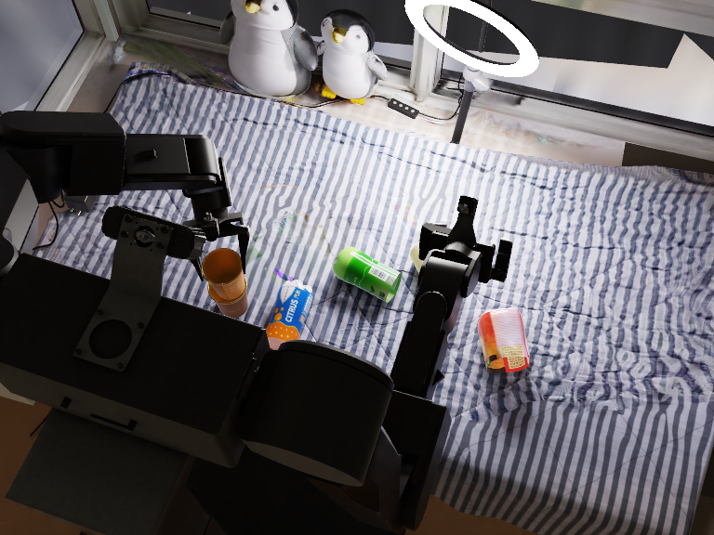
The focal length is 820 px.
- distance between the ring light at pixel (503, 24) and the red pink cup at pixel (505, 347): 0.5 m
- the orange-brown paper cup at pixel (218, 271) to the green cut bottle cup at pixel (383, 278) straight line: 0.3 m
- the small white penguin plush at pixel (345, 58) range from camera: 1.7 m
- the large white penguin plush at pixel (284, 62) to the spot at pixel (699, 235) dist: 0.9 m
